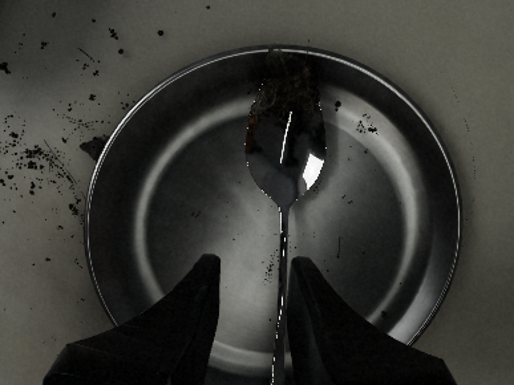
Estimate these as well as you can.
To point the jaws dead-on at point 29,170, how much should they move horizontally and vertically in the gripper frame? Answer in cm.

To line the gripper up with point 29,170 in its own frame, it should move 13.5 cm left and 1.2 cm up.

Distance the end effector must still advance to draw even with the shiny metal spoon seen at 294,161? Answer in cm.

7.1 cm.

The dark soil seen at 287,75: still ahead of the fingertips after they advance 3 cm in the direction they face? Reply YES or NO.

YES

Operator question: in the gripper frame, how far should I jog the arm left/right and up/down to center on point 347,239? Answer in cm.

To center point 347,239 on the tool axis, the gripper moves 4.8 cm right and 2.2 cm down.

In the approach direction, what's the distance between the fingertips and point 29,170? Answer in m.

Approx. 0.071 m.

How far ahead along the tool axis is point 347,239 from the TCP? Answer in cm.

6.5 cm from the fingertips.

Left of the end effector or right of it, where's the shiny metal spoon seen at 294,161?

The shiny metal spoon seen at 294,161? right.

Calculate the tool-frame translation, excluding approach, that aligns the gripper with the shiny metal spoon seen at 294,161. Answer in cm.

The gripper should go 1.8 cm right and 2.1 cm up.

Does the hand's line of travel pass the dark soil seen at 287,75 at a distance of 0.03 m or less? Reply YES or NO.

NO

